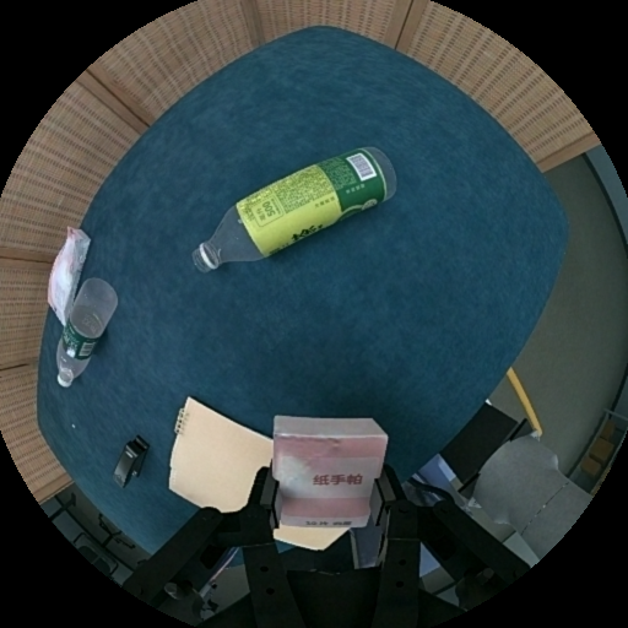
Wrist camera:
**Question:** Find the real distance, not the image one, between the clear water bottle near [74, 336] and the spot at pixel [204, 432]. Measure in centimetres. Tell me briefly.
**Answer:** Roughly 23 cm.

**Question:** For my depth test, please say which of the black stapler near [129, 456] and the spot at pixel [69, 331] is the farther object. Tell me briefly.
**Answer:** The black stapler near [129, 456] sits farther back.

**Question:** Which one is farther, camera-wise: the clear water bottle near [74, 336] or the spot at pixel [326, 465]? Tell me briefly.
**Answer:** Probably the clear water bottle near [74, 336].

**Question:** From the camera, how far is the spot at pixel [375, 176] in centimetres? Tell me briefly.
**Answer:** Maybe 18 cm.

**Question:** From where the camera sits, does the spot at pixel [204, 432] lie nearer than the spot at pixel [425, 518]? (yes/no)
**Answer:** no

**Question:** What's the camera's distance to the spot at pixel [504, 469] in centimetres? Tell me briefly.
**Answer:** The spot at pixel [504, 469] sits about 21 cm away.

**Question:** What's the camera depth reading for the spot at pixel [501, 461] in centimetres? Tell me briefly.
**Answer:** Approximately 23 cm.

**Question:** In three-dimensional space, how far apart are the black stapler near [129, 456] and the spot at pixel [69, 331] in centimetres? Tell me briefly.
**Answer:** It's about 20 cm.

